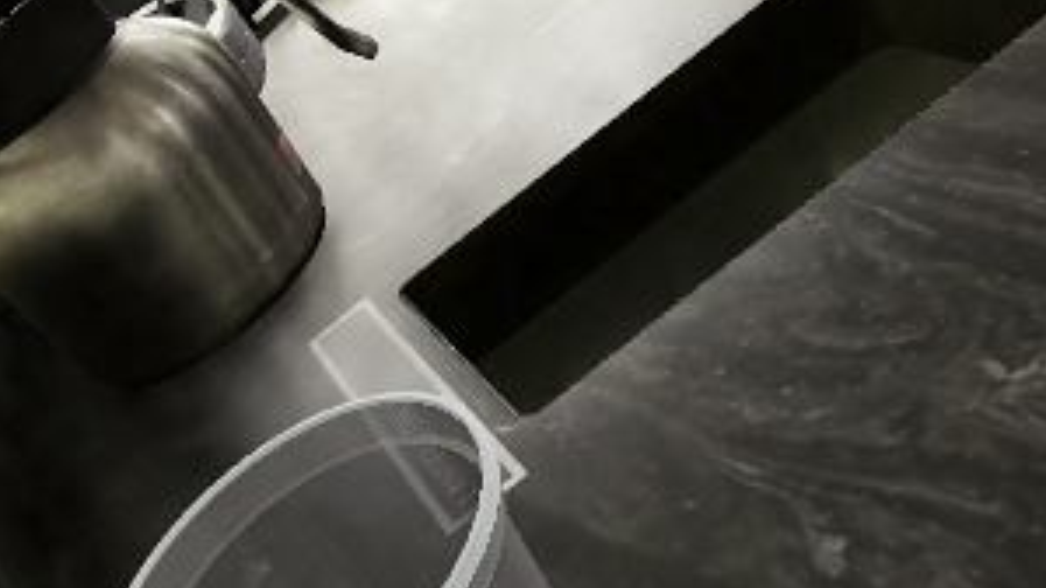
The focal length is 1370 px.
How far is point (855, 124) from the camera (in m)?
0.710
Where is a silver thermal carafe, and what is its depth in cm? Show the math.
Location: (110, 236)
Endpoints: (23, 4), (297, 278)
Apparent size = sqrt((297 - 23)**2 + (278 - 4)**2) = 387 px
True size ~ 16.7 cm
Distance = focal length * true size / apparent size = 1370 * 16.7 / 387 = 59.1 cm
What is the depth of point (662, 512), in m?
0.388
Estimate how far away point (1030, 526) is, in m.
0.314
